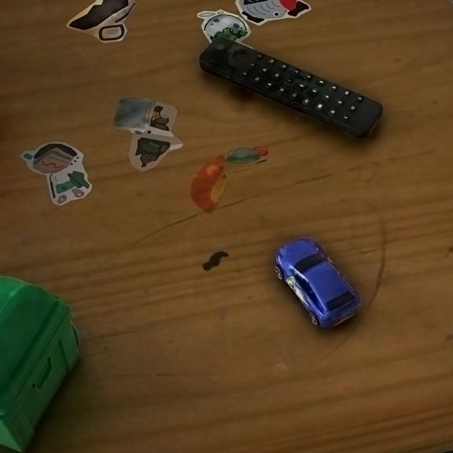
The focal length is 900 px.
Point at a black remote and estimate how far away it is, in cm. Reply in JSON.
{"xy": [246, 61], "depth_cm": 72.3}
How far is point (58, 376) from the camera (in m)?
0.56
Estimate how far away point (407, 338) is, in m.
0.60
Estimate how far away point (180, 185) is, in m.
0.67
